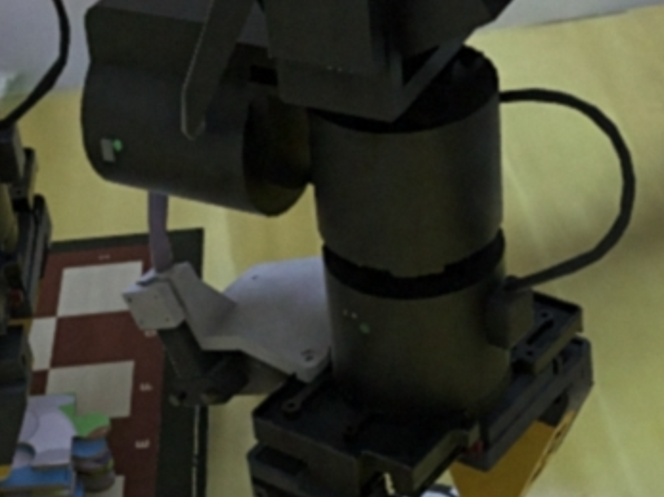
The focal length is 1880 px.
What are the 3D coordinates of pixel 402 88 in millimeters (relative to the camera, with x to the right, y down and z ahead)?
(19, -43, 506)

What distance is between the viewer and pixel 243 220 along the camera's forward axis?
3.103 ft

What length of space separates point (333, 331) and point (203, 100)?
3.72 inches

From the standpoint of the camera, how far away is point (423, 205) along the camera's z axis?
540 millimetres

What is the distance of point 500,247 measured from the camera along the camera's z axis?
577 mm

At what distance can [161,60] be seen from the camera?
22.16 inches

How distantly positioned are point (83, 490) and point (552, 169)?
35.1 cm

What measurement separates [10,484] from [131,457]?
0.06m

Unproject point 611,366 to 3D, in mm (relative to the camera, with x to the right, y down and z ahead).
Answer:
(123, 52, 833)

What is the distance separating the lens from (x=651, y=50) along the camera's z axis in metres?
1.06

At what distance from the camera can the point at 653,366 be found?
831 mm

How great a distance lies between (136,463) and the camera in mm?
732

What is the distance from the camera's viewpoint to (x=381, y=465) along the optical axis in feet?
1.87

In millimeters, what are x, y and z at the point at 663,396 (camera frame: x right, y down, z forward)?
(142, 64, 814)

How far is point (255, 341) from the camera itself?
615 millimetres
